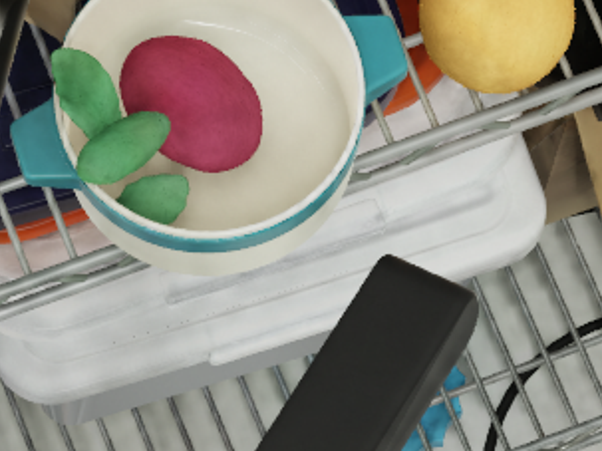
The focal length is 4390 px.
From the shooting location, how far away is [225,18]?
1828 mm

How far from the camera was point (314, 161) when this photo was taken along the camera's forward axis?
1809 mm

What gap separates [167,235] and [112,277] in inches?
3.36

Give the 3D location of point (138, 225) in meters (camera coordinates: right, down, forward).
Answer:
(-0.065, 0.000, 1.740)

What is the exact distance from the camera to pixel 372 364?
56.24 inches

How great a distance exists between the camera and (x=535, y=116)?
1.847m

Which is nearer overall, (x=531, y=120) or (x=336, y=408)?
(x=336, y=408)

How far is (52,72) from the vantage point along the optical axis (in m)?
1.742

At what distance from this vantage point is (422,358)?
1.429 m

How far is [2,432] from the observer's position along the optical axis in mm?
2537

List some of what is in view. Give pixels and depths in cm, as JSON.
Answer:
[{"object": "orange ball", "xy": [465, 26], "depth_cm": 177.7}]

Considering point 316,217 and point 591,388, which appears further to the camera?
point 591,388

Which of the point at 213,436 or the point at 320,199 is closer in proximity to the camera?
the point at 320,199

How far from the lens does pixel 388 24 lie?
5.822 feet

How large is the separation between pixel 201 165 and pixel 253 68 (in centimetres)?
6.7

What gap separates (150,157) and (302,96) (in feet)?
0.326

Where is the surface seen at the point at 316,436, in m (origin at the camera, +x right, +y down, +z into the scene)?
(0.005, 0.068, 1.415)
